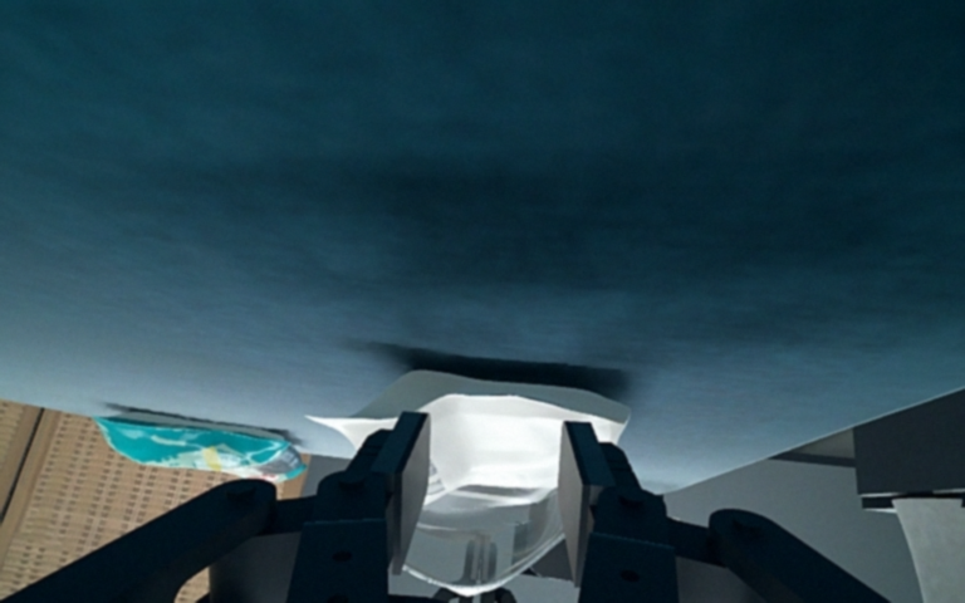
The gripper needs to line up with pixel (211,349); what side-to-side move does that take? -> 10.5 centimetres left, more or less.
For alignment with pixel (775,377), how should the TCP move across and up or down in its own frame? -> You'd move 7.4 centimetres right and 1.8 centimetres up.
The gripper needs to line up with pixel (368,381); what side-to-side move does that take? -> 5.3 centimetres left, more or less.
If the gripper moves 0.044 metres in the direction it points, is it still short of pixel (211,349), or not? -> Yes.
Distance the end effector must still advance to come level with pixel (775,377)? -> 1.5 centimetres.
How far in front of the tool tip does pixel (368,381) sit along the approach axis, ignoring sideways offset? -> That'd be 8.9 centimetres.
